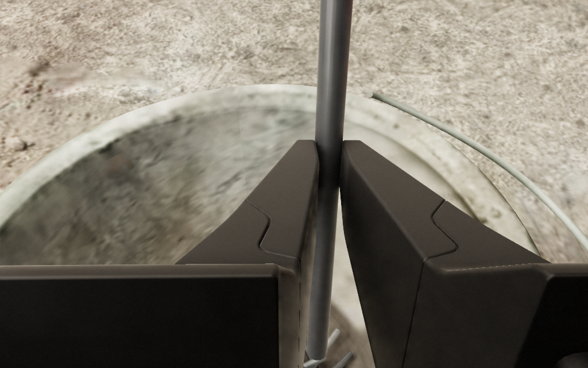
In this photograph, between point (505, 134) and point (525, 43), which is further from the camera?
point (525, 43)

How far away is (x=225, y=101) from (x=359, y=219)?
210 millimetres

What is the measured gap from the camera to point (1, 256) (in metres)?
0.269

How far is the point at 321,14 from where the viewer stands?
0.300 feet

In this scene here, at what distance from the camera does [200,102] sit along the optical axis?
287 mm

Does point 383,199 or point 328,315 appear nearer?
point 383,199

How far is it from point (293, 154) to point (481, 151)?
0.221 meters

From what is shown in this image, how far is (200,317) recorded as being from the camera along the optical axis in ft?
0.130

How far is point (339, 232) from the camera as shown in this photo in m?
0.372

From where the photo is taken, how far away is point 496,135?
0.595 metres

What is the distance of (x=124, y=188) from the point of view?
0.314m

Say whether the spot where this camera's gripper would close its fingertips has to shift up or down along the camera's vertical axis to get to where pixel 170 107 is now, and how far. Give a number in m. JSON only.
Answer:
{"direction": "up", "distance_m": 0.039}

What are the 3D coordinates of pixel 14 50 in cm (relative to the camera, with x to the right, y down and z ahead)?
(-39.3, -18.7, 69.6)

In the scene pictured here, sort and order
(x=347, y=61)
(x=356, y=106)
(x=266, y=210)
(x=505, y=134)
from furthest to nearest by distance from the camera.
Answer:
(x=505, y=134)
(x=356, y=106)
(x=347, y=61)
(x=266, y=210)

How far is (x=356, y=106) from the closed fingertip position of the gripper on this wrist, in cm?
18.3

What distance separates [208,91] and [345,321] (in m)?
0.255

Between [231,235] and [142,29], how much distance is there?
719mm

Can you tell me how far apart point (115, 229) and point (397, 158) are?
0.639ft

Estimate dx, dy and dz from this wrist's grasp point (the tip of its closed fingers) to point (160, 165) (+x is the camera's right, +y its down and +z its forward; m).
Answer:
(-0.091, -0.006, 0.199)

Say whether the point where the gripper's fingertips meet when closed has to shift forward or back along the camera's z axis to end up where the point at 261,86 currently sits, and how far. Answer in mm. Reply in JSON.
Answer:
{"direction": "forward", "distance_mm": 181}

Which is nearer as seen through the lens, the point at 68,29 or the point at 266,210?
the point at 266,210

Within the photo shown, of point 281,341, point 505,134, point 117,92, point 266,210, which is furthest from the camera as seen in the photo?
point 117,92

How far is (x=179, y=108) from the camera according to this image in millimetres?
285

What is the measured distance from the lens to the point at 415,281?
0.065 metres

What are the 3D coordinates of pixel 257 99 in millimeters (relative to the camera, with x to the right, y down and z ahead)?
(-21, -49, 288)

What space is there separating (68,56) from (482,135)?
1.835 feet

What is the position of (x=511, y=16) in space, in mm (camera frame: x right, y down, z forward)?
(315, -242, 717)
